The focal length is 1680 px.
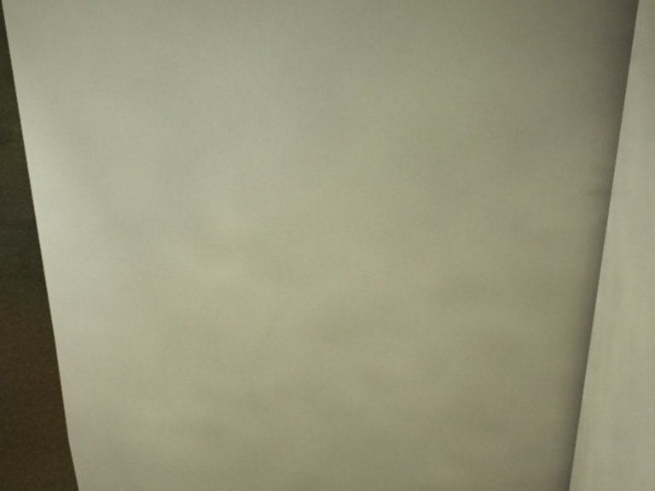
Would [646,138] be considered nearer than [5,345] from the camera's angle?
Yes

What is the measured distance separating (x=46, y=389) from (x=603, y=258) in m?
2.039

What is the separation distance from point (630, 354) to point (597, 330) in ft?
1.982

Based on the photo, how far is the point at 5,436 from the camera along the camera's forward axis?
5.187 meters

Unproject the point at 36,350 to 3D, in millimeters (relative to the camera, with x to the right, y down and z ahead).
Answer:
(-950, 344, 5467)

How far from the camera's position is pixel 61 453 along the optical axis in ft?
16.843

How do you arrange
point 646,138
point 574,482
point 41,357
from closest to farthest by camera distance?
point 646,138 < point 574,482 < point 41,357

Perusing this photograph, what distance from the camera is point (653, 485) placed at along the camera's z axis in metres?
3.211

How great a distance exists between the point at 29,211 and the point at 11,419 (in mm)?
1006

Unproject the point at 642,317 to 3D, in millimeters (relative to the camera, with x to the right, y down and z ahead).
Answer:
(645, 147, 3426)

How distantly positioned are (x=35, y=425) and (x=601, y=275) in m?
1.984

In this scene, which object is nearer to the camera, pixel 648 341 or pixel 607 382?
pixel 648 341

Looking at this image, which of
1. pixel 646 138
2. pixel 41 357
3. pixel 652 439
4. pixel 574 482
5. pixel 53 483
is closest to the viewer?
pixel 652 439

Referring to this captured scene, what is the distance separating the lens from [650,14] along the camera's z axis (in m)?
3.458

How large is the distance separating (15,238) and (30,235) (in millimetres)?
51

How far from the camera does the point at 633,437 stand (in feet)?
11.494

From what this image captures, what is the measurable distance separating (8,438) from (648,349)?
8.182ft

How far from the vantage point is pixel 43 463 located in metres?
5.106

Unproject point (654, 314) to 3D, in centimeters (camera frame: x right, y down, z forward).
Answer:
(63.8, 13.4, 327.0)

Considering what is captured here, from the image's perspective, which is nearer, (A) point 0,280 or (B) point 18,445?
(B) point 18,445

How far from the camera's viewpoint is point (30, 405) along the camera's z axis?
5286 mm

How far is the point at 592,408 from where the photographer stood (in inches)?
166.88

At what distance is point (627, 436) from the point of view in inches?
141.45
